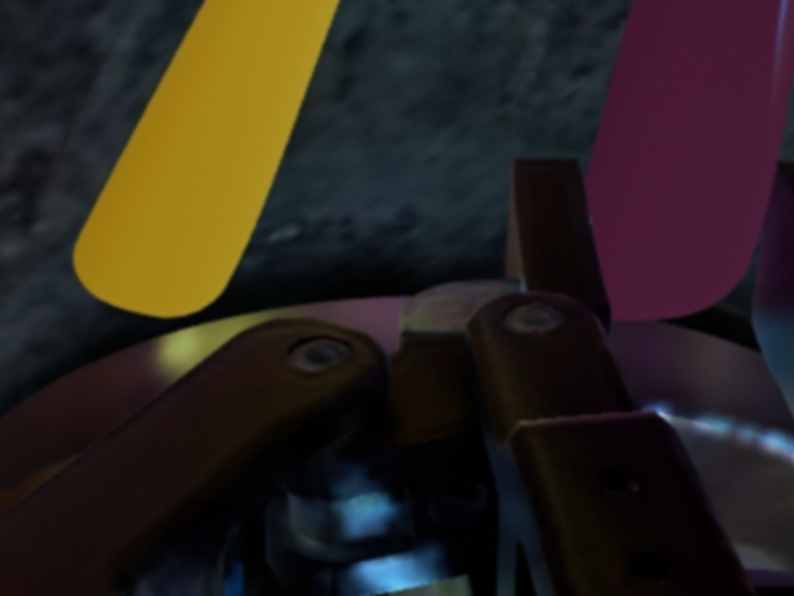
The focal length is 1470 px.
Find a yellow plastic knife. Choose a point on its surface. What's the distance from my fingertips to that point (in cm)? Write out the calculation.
Where the fingertips would meet: pixel (664, 240), depth ~ 17.0 cm
Yellow plastic knife: pixel (278, 27), depth ~ 17.6 cm
Ahead = object depth - fingertip depth = 17.6 - 17.0 = 0.6 cm
Right of the fingertips ~ -4.5 cm
Down from the fingertips ~ -2.5 cm
Distance = sqrt(ahead**2 + right**2 + down**2) = sqrt(0.6**2 + (-4.5)**2 + (-2.5)**2) = 5.2 cm
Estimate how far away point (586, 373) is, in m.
0.116
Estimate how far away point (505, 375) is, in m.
0.116
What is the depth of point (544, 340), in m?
0.121
